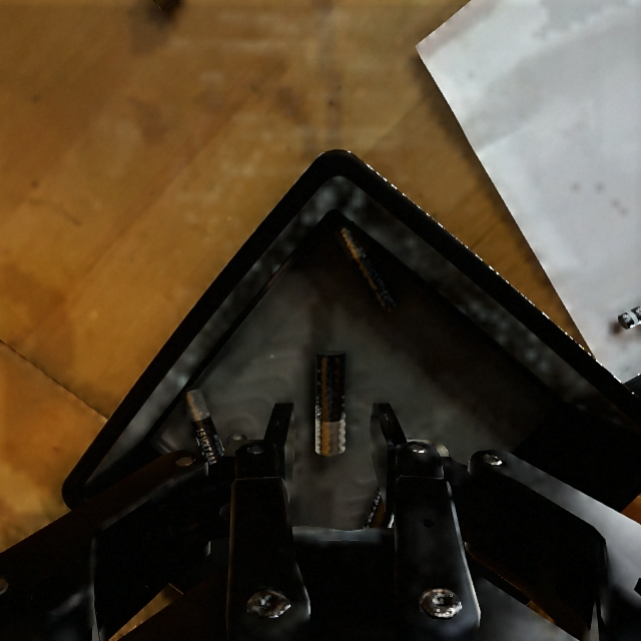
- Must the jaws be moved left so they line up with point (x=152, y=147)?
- yep
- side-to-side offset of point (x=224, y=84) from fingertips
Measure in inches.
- 1.7 in to the left
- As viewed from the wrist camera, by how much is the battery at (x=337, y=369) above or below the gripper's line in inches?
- 0.5 in up
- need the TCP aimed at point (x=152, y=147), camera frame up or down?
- up
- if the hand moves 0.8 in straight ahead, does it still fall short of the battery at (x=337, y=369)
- yep
